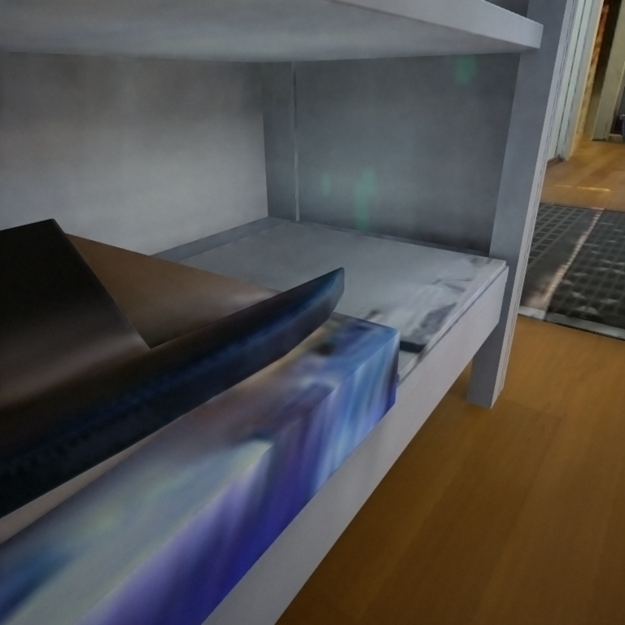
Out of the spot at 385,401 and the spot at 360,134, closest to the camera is the spot at 385,401.
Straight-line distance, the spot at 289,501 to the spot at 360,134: 0.421 m.
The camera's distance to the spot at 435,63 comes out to 0.431 m.
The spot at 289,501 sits 0.167 m from the camera.
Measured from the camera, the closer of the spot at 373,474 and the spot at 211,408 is the spot at 211,408.
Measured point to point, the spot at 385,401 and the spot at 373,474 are 0.062 m apart.
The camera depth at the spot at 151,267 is 0.238 m.
